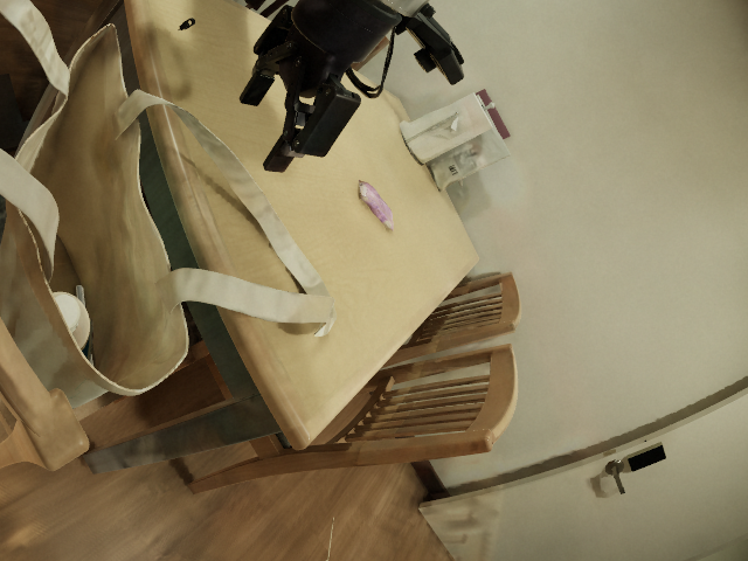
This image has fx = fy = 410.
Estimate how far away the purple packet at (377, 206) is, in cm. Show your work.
Real size ≈ 11.8 cm
Edges: (358, 182), (393, 225)
Size in pixels = √((393 - 358)² + (225 - 182)²) = 55 px
Depth = focal length × real size / size in pixels = 410 × 11.8 / 55 = 88.0 cm
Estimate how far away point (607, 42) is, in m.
1.380
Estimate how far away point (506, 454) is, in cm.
180.4
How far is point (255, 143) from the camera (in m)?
0.544
